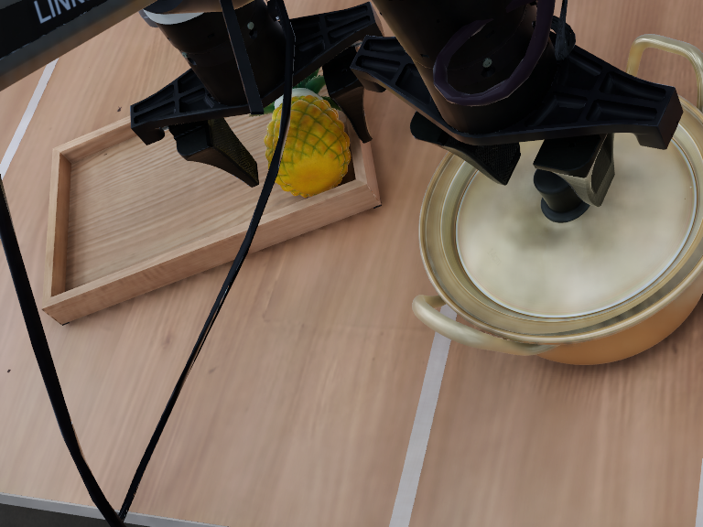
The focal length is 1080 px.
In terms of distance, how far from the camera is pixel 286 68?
61.5 cm

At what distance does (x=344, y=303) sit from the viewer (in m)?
0.699

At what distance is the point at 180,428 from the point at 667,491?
1.020 ft

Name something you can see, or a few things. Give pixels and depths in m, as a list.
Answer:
- gold pot [458,332]: 0.541 m

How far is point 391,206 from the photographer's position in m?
0.726

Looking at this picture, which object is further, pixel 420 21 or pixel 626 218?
pixel 626 218

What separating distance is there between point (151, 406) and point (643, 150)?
358mm

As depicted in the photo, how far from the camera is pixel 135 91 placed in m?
0.910

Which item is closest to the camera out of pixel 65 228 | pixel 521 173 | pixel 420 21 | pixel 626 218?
pixel 420 21

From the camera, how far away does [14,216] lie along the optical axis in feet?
2.919

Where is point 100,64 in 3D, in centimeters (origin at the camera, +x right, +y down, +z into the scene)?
(-22.1, -17.5, 95.1)

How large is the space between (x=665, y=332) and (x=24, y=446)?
44.0cm

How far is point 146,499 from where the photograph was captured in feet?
2.243

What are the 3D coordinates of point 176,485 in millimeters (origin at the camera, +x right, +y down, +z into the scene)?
(-110, 139, 679)

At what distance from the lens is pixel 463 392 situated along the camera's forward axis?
629 millimetres

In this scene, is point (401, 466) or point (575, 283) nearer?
point (575, 283)

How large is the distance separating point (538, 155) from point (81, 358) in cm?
41.2

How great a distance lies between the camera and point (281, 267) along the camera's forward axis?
73.8cm
